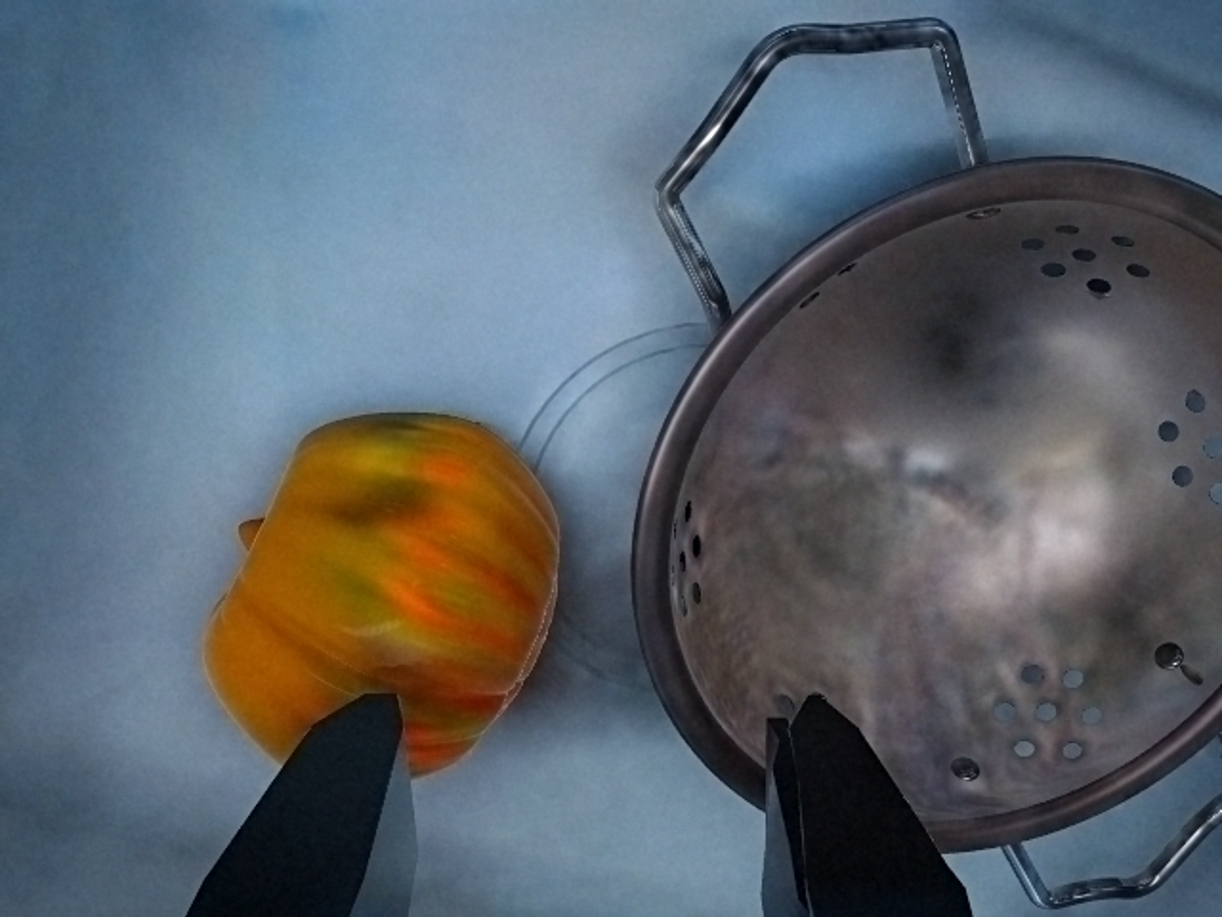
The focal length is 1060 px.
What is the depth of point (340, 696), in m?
0.144
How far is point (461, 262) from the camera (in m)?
0.157
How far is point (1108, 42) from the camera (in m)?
0.152
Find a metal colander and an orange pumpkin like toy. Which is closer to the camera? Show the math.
Metal colander: at (1020, 488), depth ≈ 17.3 cm
Orange pumpkin like toy: at (422, 526), depth ≈ 14.6 cm
Depths: 14.6 < 17.3
Closer: orange pumpkin like toy
